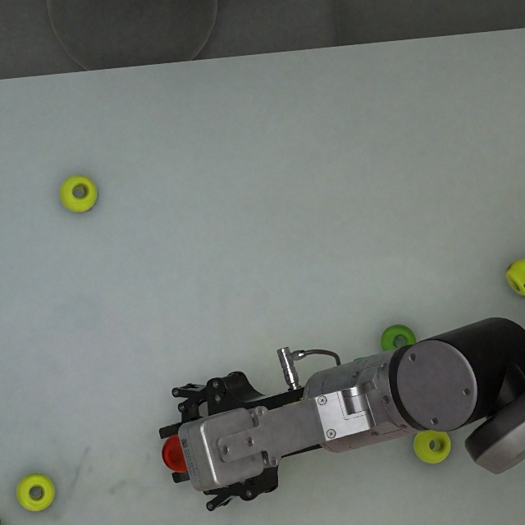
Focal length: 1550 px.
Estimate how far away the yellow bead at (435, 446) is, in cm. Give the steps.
Physical size ≈ 2.8 cm
Edge pixels: (413, 446), (450, 446)
Size in the image = 450 - 413 = 37 px
Distance = focal length × physical size / size in the image = 1550 × 2.8 / 37 = 117.3 cm
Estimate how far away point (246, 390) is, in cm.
109.8
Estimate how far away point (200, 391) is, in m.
1.11
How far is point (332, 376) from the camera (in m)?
1.02
